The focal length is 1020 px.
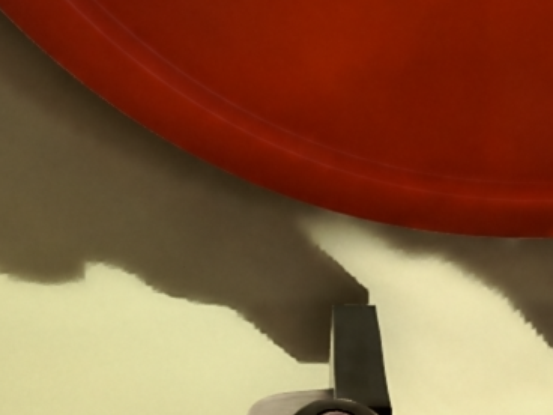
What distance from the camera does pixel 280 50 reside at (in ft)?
0.406

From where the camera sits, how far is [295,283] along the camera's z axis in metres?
0.163

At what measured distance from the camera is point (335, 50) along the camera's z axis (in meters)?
0.123

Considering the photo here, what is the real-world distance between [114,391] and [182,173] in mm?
54

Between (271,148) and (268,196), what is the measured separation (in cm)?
2.0

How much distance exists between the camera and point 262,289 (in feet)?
0.538

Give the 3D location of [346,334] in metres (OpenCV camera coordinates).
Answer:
(0.010, 0.019, 0.150)

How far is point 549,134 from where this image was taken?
13.1 centimetres

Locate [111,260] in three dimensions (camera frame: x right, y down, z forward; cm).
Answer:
(-2.6, 0.8, 16.1)

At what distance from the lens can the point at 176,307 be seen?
16.7 cm

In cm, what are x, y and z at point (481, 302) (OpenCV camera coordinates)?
(3.4, 1.6, 16.5)

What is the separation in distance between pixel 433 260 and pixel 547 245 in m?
0.018

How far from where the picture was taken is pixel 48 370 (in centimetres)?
17.9

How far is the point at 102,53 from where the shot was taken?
0.123m

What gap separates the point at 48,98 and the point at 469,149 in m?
0.057

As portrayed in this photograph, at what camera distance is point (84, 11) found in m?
0.120
